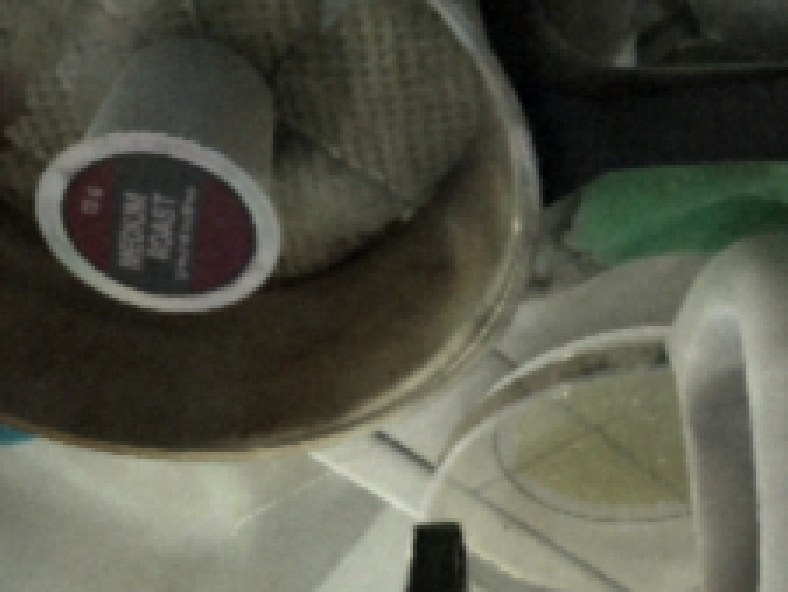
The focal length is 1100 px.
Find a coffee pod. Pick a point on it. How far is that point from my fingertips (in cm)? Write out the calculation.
Where the fingertips would meet: pixel (679, 559), depth ≈ 16.8 cm
Coffee pod: pixel (201, 106), depth ≈ 23.0 cm
Forward = object depth - fingertip depth = 23.0 - 16.8 = 6.2 cm
Right of the fingertips ≈ -9.0 cm
Down from the fingertips ≈ -8.1 cm
Total distance = sqrt(forward^2 + right^2 + down^2) = sqrt(6.2^2 + (-9.0)^2 + (-8.1)^2) = 13.6 cm
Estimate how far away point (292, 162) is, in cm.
27.4
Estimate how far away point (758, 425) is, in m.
0.23
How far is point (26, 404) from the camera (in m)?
0.27
